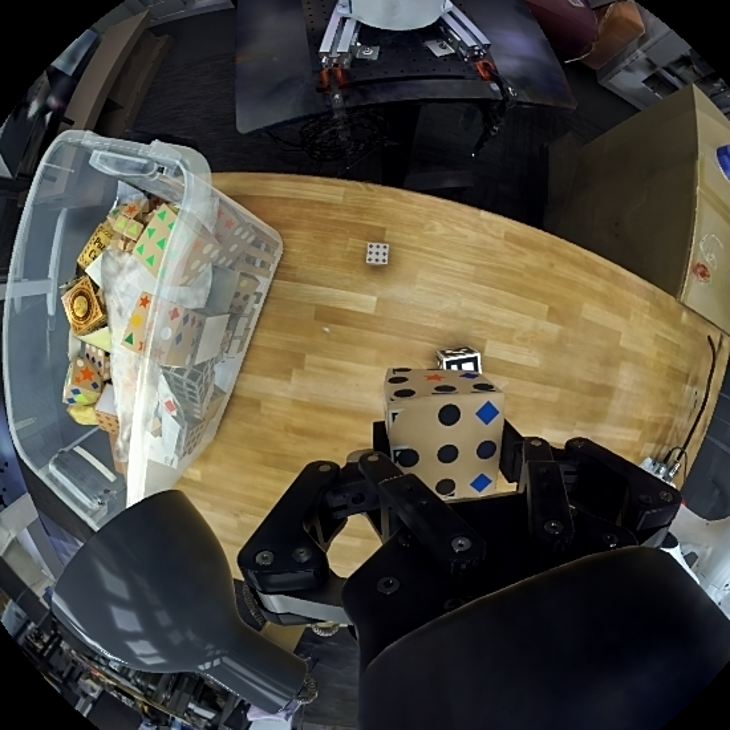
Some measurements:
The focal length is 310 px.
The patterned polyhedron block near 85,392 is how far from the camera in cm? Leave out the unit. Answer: 34.2
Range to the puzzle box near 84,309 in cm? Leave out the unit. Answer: 28.4
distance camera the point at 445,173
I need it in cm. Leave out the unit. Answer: 99.8
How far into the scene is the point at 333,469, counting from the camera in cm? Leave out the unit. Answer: 11.0
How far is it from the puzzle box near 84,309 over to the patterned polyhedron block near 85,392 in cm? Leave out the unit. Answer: 14.2
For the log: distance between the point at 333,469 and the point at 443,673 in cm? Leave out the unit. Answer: 8.8
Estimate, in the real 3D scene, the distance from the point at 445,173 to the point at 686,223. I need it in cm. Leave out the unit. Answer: 84.9
